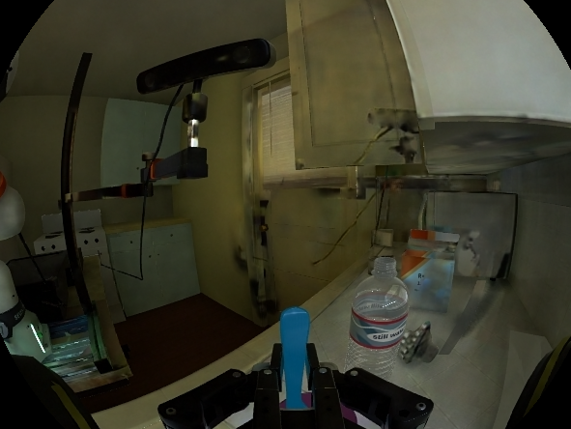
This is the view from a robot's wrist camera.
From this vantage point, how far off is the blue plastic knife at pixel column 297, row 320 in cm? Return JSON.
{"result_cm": 15.5}
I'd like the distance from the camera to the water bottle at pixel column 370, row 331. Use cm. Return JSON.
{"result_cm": 20.5}
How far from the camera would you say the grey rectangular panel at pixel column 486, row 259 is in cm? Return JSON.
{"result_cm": 41.8}
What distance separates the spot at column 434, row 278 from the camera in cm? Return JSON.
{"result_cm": 37.9}
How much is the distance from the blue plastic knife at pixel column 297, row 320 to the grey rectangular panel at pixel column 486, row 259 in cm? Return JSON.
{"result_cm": 62.2}
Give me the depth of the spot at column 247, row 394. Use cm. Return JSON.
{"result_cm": 9.6}
